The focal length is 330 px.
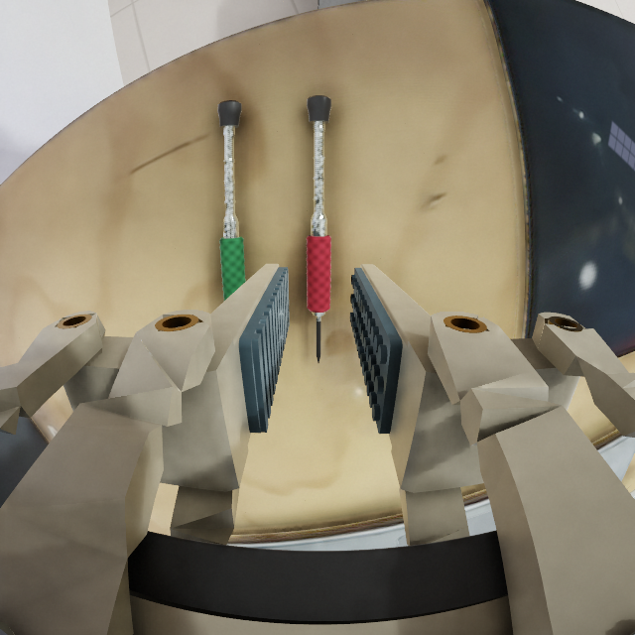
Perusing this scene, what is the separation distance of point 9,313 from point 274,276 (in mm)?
188

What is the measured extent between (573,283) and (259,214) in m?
0.15

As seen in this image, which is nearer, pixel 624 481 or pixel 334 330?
pixel 334 330

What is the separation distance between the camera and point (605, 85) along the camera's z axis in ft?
0.29

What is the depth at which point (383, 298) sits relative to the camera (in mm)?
67

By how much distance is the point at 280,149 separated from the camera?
115mm

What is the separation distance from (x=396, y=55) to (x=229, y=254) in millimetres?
106

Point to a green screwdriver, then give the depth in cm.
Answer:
(229,258), 12.1 cm

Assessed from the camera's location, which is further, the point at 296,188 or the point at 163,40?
the point at 163,40

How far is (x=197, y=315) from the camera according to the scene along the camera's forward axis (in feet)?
0.14

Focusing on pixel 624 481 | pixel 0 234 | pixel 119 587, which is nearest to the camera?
pixel 119 587

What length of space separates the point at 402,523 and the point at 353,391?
10.4 cm

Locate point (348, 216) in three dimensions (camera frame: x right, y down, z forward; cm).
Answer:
(1.2, -4.0, 12.5)

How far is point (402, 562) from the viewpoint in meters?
0.02

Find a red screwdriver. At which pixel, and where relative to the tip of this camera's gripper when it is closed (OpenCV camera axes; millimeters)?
(321, 284), offset (1, -7, 24)

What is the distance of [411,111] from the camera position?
4.28 inches

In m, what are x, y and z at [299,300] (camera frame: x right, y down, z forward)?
(-0.008, -0.007, 0.138)

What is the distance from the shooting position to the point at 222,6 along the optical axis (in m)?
0.60

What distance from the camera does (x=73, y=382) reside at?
38 mm
